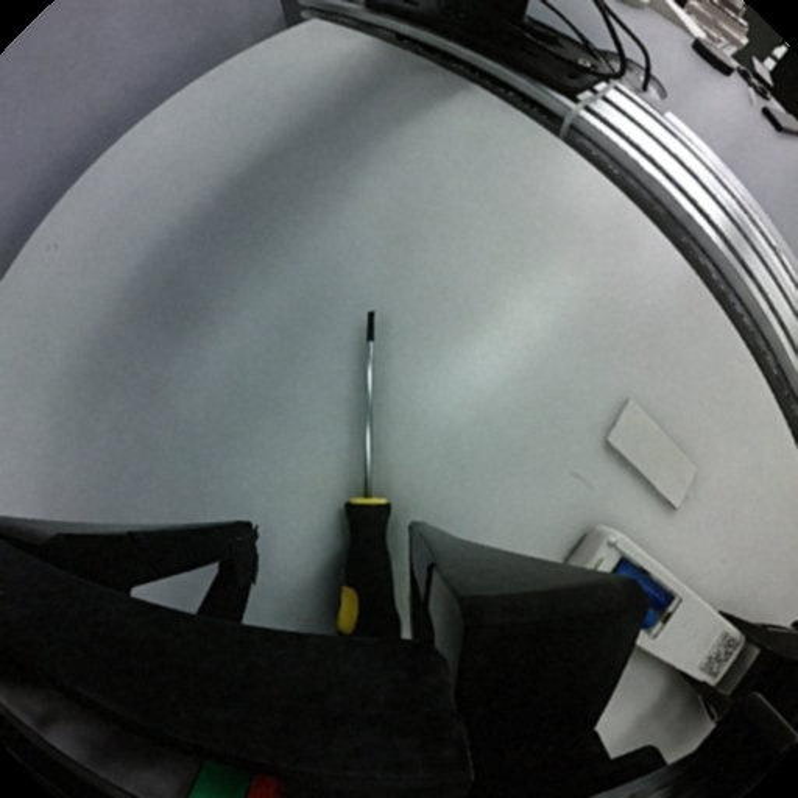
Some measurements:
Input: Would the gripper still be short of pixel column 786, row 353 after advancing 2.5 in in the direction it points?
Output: No
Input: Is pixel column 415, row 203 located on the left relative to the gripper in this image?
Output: No
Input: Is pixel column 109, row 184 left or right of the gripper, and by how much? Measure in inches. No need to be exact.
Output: Left 7 in
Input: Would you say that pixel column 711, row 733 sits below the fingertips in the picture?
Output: Yes
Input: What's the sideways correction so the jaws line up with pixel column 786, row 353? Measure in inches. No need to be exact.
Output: Right 11 in
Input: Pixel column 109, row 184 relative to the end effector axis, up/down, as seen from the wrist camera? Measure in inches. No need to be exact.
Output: Up 7 in
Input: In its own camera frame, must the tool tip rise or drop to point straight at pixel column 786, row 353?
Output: Up
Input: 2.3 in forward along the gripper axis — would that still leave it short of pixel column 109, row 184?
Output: Yes
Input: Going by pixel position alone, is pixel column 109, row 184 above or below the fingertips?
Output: Above
